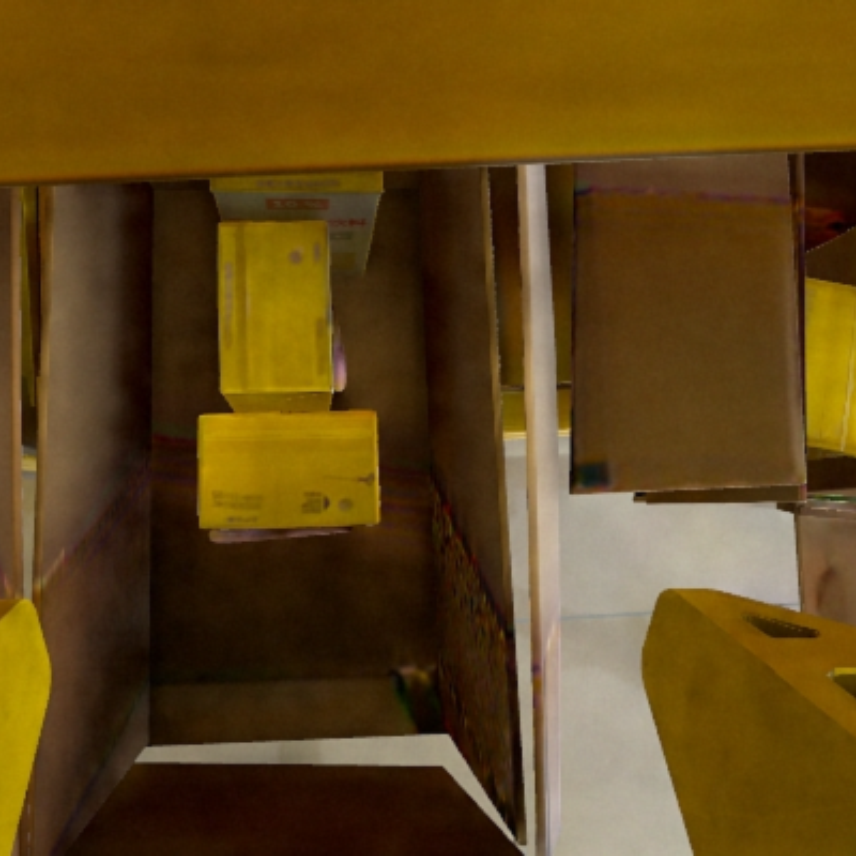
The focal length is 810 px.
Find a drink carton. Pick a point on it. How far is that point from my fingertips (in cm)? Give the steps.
Where the fingertips would meet: at (350, 630), depth ≈ 9.4 cm
Drink carton: at (268, 289), depth ≈ 29.1 cm
Ahead = object depth − fingertip depth = 29.1 − 9.4 = 19.7 cm
Right of the fingertips ≈ -3.0 cm
Down from the fingertips ≈ -7.3 cm
Straight-line distance = √(ahead² + right² + down²) = √(19.7² + (-3.0)² + (-7.3)²) = 21.2 cm
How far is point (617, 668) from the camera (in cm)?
77.2
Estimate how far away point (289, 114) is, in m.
0.080
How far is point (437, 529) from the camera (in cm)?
37.5
